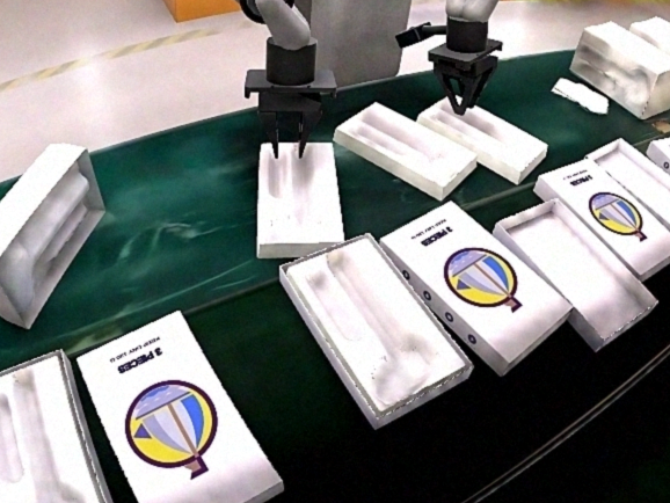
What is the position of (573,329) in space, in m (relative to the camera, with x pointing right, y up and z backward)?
(0.255, -0.086, -0.530)

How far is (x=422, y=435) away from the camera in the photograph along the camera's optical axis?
0.450 meters

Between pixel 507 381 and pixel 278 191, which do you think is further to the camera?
pixel 278 191

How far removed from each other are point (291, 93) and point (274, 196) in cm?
13.4

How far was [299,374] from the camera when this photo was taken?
485 mm

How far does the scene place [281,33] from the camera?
0.521m

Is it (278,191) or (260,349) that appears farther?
(278,191)

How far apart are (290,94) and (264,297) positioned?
0.220 metres

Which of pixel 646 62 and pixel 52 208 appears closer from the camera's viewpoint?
pixel 52 208

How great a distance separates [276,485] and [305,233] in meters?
0.304

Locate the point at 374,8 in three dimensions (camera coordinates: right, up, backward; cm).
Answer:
(6.0, 41.4, -84.5)

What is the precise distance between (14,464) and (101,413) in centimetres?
10.3

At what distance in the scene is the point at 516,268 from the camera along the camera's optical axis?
1.794 ft

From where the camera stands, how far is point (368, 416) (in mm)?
453

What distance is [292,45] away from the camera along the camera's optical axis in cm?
53.4

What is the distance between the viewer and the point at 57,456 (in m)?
0.388

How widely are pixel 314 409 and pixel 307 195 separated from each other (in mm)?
283

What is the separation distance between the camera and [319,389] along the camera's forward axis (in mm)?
476

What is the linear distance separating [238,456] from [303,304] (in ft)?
0.531

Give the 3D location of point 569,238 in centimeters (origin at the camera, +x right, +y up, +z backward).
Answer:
(29.1, 1.6, -61.8)

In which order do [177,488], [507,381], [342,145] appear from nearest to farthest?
1. [177,488]
2. [507,381]
3. [342,145]

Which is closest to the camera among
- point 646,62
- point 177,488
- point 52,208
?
point 177,488

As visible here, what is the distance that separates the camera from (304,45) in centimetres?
54.1
